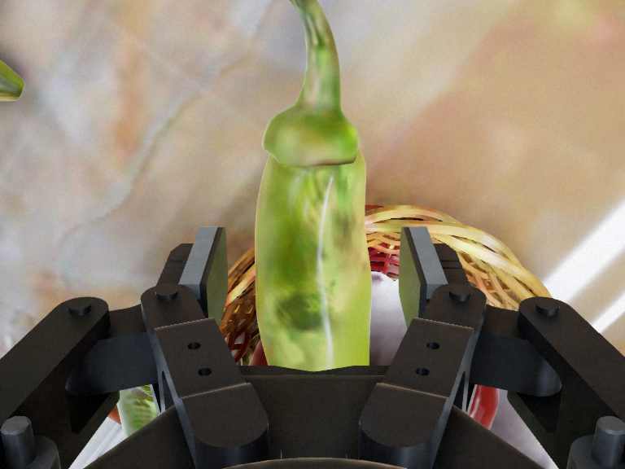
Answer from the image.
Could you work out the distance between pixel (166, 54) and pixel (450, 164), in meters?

0.11 m.

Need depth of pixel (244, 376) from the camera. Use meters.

0.14 m.

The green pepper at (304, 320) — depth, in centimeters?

23 cm.

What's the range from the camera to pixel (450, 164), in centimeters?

29 cm.

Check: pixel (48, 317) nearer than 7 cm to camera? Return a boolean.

False

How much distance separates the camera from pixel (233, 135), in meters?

0.28 m.

